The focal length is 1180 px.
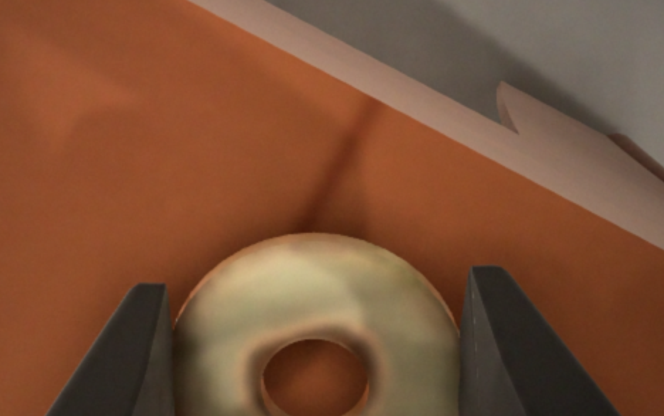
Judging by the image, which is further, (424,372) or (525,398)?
(424,372)

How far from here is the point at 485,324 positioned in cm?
9.9

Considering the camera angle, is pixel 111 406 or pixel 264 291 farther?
pixel 264 291

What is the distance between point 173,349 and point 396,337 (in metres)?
0.022

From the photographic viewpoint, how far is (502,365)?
0.091 m

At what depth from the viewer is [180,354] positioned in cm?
11.4

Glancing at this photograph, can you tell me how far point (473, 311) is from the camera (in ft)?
0.350

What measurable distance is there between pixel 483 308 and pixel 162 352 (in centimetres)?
2.9

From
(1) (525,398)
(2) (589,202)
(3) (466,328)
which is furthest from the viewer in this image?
(2) (589,202)

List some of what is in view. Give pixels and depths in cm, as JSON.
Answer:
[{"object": "white washer", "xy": [373, 288], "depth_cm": 11.1}]

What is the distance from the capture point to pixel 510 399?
89mm

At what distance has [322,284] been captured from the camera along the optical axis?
0.111 meters

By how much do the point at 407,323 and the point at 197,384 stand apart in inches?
0.85

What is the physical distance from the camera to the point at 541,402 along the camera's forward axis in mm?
85

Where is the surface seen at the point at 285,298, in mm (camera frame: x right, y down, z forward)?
(-4, 9, 112)

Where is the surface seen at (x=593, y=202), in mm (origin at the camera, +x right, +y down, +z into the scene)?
(37, -1, 170)

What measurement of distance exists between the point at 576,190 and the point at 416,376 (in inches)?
2.69

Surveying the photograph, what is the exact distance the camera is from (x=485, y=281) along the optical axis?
104 millimetres
